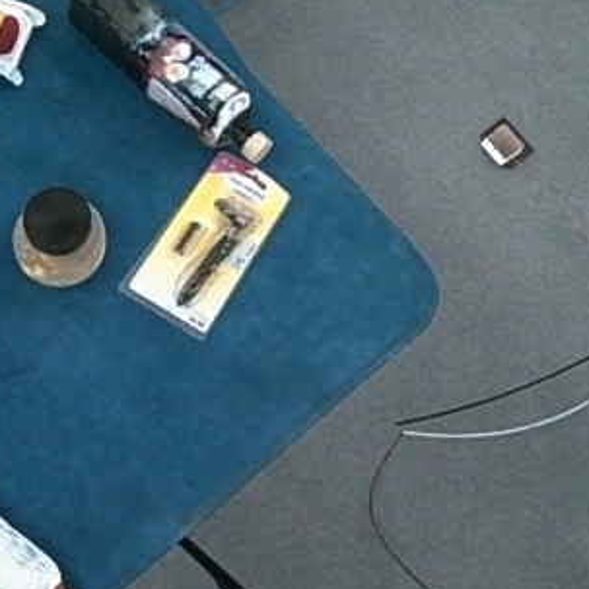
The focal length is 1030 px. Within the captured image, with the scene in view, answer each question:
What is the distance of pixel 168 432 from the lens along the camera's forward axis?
103.9 centimetres

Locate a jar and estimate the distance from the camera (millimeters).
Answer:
(80, 271), 1018 millimeters

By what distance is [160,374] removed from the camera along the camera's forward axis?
105.5 centimetres

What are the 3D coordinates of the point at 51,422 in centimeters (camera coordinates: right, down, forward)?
(-24.0, 12.6, 102.2)

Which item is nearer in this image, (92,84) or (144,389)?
(144,389)

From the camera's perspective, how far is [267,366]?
3.532ft

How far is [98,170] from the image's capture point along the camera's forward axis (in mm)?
1108

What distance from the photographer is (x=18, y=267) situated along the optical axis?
1.061 m

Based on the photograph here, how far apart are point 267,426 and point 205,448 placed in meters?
0.067

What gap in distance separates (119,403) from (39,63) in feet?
1.292

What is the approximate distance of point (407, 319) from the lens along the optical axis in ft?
3.669

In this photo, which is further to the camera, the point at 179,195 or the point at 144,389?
the point at 179,195

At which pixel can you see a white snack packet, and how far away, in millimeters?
(0, 20), 1104 millimeters

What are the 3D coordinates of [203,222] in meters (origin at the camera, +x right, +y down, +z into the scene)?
(-0.098, -0.077, 1.105)

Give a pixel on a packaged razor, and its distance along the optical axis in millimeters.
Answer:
[205,238], 1100 millimeters

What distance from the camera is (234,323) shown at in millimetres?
1084

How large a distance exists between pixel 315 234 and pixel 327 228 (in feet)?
0.050

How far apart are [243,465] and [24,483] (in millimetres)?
214

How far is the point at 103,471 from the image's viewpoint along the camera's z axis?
1017 mm
